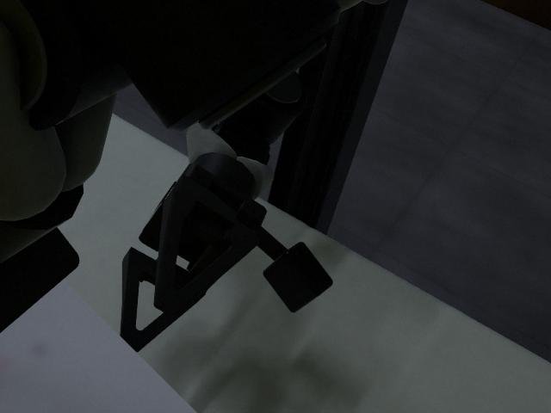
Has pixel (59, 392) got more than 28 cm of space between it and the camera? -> Yes.
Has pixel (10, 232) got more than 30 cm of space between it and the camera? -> No.
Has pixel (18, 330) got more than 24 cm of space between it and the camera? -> Yes.
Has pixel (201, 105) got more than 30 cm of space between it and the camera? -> No.
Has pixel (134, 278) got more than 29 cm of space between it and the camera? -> Yes.
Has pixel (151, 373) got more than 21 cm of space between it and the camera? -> Yes.
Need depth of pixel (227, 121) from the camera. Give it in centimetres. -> 54.6
